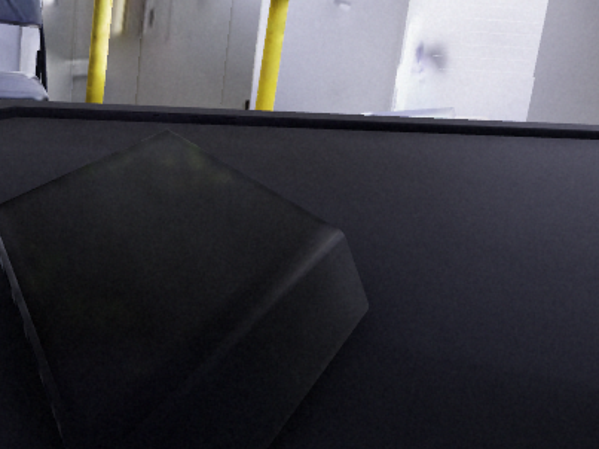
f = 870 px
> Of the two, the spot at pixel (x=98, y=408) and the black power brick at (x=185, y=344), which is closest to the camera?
That would be the spot at pixel (x=98, y=408).
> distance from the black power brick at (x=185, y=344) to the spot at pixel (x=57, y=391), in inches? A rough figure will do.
Somewhere around 1 inch.
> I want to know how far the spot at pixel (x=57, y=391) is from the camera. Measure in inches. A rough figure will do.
The spot at pixel (x=57, y=391) sits about 5 inches away.
